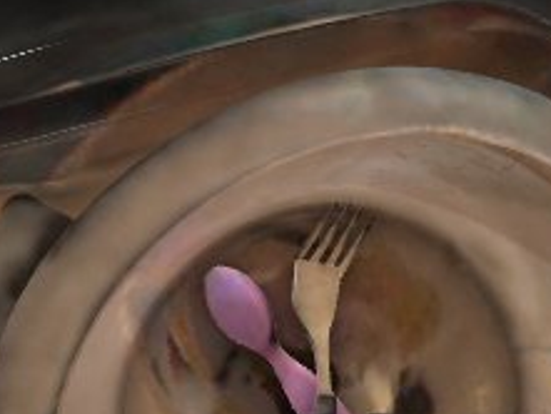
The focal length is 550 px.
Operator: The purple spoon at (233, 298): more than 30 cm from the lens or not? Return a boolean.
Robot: false
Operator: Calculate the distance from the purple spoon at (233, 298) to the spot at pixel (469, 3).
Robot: around 15.6 cm
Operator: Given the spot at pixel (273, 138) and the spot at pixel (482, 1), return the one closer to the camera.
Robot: the spot at pixel (273, 138)
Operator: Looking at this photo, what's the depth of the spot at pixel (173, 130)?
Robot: around 14.8 cm
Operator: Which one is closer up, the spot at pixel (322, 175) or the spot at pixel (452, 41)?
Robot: the spot at pixel (452, 41)
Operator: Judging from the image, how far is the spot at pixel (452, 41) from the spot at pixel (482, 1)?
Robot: around 1.8 cm
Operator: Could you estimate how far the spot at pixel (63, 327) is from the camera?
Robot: around 10.4 cm
